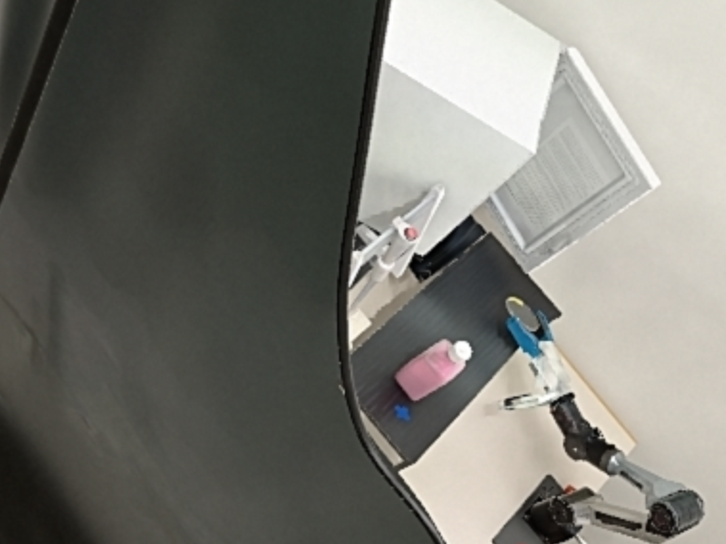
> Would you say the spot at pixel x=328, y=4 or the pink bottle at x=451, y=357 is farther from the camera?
pink bottle at x=451, y=357
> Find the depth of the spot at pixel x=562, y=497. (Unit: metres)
2.23
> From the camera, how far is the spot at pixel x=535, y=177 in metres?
2.27
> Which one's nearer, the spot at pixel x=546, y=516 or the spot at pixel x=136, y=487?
spot at pixel x=136, y=487
